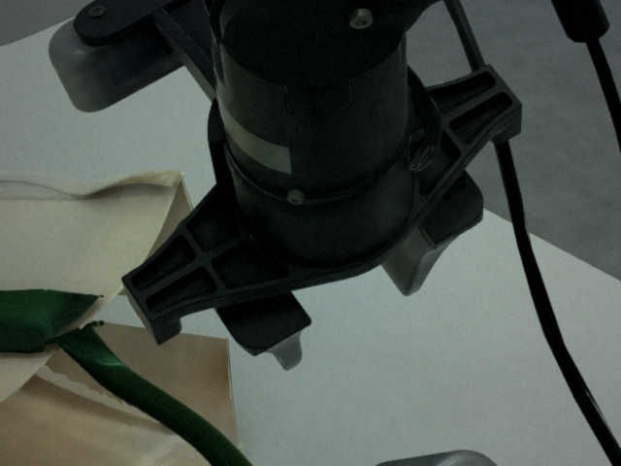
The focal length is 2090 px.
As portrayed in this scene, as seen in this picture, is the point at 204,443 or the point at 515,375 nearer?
the point at 204,443

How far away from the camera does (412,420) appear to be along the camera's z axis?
102.3 centimetres

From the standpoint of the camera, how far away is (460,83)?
70.0 cm

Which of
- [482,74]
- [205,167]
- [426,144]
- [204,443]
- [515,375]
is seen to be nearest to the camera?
[426,144]

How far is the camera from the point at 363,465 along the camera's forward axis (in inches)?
39.13

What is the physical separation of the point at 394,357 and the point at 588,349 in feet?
0.333

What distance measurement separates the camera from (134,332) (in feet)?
3.197

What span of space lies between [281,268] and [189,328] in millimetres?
405

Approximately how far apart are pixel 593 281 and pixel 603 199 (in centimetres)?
142.6

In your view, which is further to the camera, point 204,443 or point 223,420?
point 223,420

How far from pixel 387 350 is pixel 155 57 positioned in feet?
1.329

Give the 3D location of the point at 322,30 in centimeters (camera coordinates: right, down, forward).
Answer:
(0.3, -5.3, 54.3)

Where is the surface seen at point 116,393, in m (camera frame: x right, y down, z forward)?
(-0.080, 0.066, 0.864)

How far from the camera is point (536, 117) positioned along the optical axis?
268.3cm

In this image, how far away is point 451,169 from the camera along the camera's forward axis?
0.685m

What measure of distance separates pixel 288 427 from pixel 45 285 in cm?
16.1

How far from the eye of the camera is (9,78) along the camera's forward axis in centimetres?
126.7

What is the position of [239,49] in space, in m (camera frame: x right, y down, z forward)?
(-0.019, -0.048, 0.547)

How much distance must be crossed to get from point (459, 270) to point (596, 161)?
4.944 ft

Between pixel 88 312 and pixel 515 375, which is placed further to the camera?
pixel 515 375

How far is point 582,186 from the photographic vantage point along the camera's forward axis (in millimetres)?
2557

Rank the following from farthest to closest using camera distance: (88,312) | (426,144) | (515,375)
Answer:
(515,375) → (88,312) → (426,144)

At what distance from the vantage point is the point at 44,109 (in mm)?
1240
